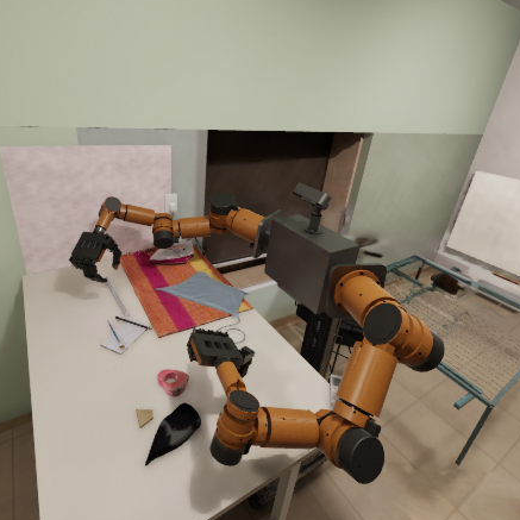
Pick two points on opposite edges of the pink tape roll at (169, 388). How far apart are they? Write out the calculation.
Actual size ≈ 10.2 cm
Opposite edges: (157, 378), (186, 386)
Apparent size = √((186 − 157)² + (386 − 378)²) = 30 px
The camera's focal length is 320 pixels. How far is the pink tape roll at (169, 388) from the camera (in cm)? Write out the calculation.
Depth = focal length × actual size ÷ apparent size = 320 × 10.2 ÷ 30 = 108.8 cm
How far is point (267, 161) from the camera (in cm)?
262.4
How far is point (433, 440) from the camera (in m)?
2.079
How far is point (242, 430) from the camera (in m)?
0.709
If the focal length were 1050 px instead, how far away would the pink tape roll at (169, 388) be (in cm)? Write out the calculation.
Depth = focal length × actual size ÷ apparent size = 1050 × 10.2 ÷ 30 = 357.0 cm
